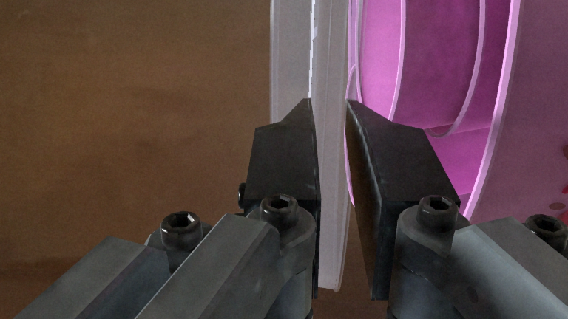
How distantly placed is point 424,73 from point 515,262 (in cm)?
11.3

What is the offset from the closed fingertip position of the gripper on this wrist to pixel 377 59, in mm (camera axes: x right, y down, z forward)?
(30, -31, 89)

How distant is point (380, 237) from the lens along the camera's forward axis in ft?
0.259

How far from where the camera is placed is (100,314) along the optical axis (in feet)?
0.154

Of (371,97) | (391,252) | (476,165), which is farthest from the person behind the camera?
(476,165)

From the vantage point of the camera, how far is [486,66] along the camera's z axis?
6.07 inches

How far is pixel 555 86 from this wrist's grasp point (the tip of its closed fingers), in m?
0.062

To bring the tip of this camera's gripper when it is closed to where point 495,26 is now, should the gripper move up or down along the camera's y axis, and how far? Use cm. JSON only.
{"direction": "up", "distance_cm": 2.6}

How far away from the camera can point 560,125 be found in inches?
5.58

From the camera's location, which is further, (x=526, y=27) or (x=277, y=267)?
(x=526, y=27)

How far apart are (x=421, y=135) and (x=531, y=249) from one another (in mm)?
46

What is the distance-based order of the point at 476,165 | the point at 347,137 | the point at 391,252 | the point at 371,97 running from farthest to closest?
1. the point at 476,165
2. the point at 371,97
3. the point at 347,137
4. the point at 391,252

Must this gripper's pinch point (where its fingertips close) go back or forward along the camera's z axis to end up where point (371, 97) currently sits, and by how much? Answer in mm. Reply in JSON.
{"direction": "forward", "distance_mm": 84}

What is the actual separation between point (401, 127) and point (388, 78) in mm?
127

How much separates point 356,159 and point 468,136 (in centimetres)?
15.2

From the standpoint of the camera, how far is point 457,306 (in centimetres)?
6.1

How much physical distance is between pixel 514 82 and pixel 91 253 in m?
0.117

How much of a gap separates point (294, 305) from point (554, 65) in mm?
103

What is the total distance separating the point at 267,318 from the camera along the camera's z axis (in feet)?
0.237

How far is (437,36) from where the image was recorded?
15.1 centimetres

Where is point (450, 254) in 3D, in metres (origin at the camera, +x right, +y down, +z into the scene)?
(0.020, 0.012, 0.061)

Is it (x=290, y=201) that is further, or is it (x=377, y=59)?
(x=377, y=59)

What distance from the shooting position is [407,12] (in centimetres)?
14.7

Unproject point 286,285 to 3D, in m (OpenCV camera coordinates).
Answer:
(0.000, 0.017, 0.069)

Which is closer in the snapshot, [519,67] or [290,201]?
[290,201]

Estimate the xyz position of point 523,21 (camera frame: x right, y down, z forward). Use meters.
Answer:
(0.060, -0.035, 0.125)

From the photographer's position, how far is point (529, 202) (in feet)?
0.528
